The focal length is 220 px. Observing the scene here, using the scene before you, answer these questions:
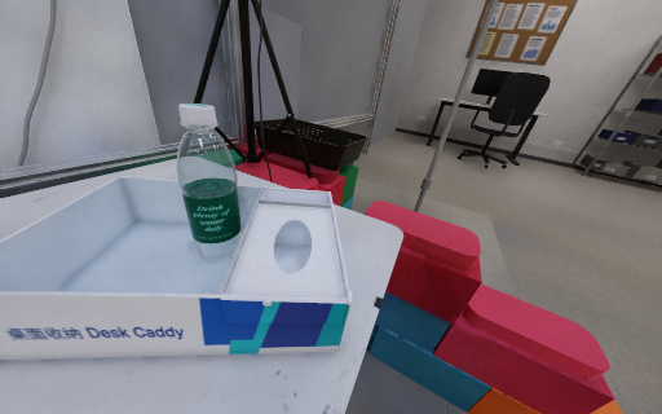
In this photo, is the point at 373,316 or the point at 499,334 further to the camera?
the point at 499,334

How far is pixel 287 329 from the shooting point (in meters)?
0.197

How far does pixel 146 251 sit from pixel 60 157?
1.680 feet

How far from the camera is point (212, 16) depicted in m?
0.761

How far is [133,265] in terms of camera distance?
27.7 centimetres

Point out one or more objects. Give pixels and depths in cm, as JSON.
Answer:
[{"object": "water bottle", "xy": [212, 170], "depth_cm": 23.9}, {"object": "basket", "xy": [341, 150], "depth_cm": 75.6}, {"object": "tripod stand", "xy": [245, 22], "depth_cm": 56.3}]

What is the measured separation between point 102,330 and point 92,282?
0.372 ft

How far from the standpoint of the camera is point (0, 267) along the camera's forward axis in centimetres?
18.9

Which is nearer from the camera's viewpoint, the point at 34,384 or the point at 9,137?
the point at 34,384

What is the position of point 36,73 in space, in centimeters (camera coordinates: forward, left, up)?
(47.6, 62.4, 28.4)

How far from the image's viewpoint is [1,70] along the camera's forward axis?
17.27 inches

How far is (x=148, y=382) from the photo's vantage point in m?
0.184

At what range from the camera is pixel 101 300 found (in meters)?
0.162

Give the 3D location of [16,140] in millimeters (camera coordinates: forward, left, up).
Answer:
(480, 674, 142)

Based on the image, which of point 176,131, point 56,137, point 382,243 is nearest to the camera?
point 382,243

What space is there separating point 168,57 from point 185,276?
2.464ft

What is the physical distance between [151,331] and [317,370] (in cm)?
14.5

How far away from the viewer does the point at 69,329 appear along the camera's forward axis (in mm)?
173
